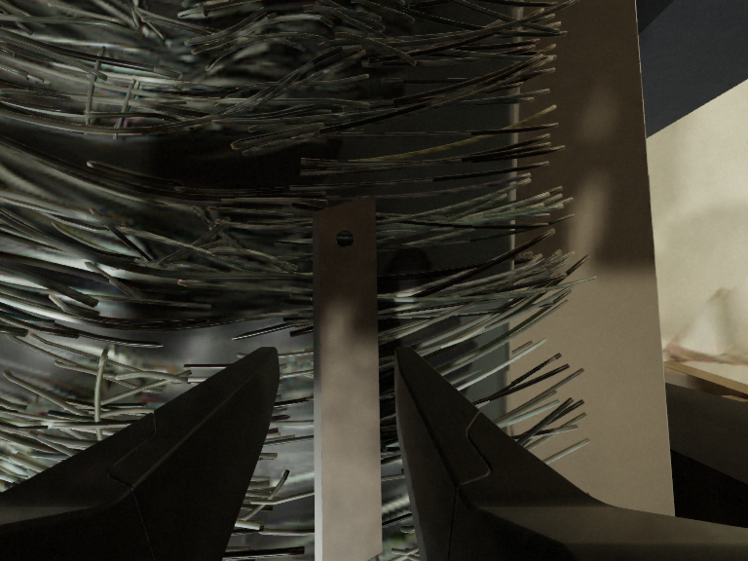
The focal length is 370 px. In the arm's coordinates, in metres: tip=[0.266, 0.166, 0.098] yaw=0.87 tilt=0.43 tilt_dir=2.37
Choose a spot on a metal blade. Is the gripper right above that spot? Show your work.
Metal blade: pixel (334, 271)
Going straight down, the gripper lands at: (338, 362)
Error right in the picture: about -0.001 m
Error up in the picture: about 0.025 m
Picture right, in the arm's axes = (cos(yaw), sin(yaw)) = (cos(0.87), sin(0.87)) = (0.645, 0.764)
Picture up, in the arm's axes = (-sin(yaw), cos(yaw)) = (-0.764, 0.645)
Move = error right * picture right + error up * picture up = -0.001 * (0.645, 0.764) + 0.025 * (-0.764, 0.645) = (-0.020, 0.015) m
Target = tip + move = (0.266, 0.166) + (-0.020, 0.015) = (0.246, 0.181) m
Distance to move = sqrt((-0.020)^2 + 0.015^2) = 0.025 m
Lined up (within 0.02 m)? 0.025 >= 0.02, so no
